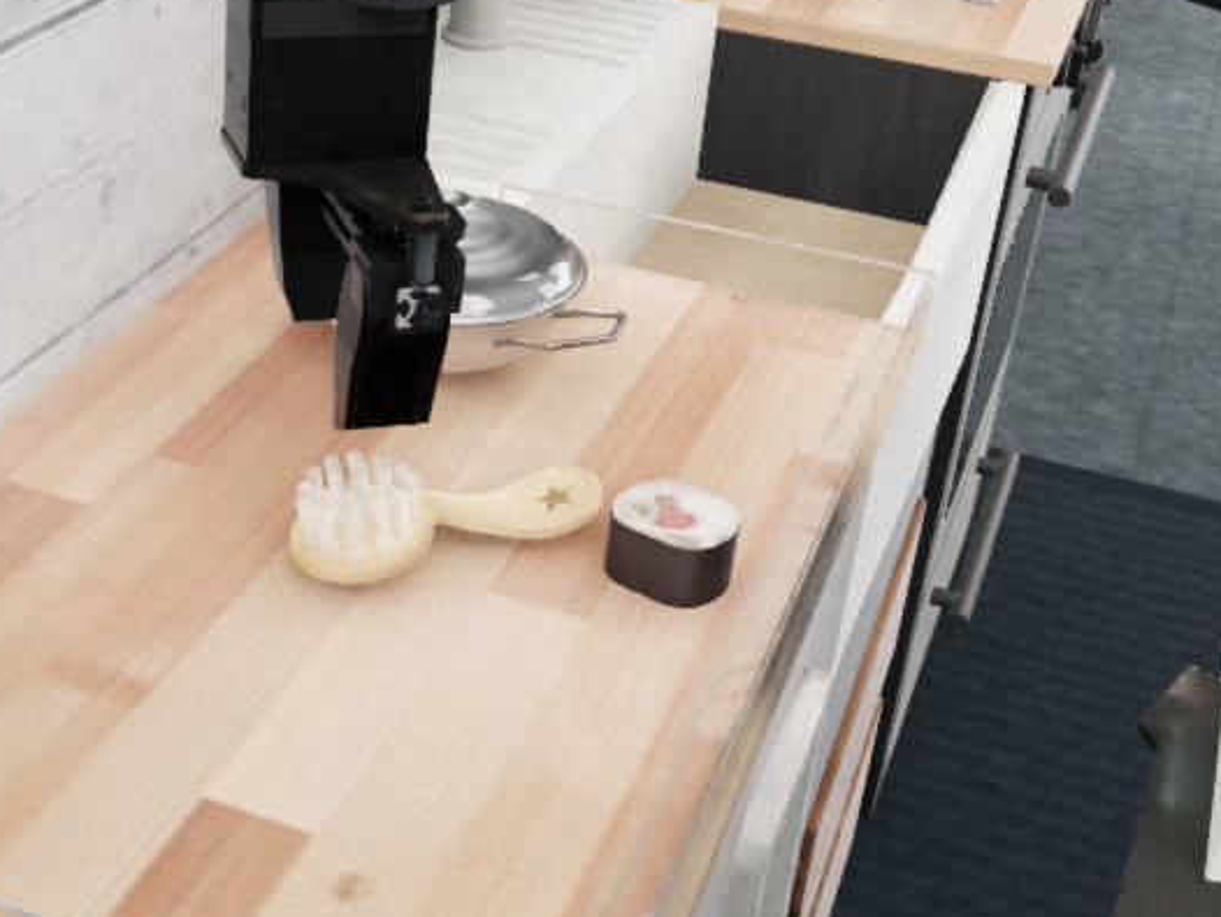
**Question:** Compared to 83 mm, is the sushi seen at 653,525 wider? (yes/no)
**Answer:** No.

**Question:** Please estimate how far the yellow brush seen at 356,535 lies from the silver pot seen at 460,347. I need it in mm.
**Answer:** 110 mm.

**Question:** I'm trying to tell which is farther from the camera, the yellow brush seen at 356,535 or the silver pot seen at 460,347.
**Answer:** The silver pot.

